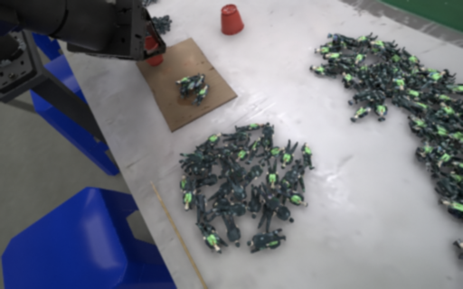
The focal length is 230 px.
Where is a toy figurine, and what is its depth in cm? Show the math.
Position in the image: (321, 69)
Edges: (310, 68), (337, 74)
Span in the image = √((337 − 310)² + (74 − 68)²) = 28 px
Real span ≈ 3.5 cm
Depth = focal length × real span / span in the image = 230 × 3.5 / 28 = 28.8 cm
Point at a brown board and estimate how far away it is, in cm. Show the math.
Position in the image: (179, 67)
Edges: (153, 97), (213, 66)
Span in the image = √((213 − 153)² + (97 − 66)²) = 68 px
Real span ≈ 9.7 cm
Depth = focal length × real span / span in the image = 230 × 9.7 / 68 = 32.8 cm
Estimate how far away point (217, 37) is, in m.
0.375
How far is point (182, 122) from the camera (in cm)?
29.8
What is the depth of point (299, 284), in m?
0.193
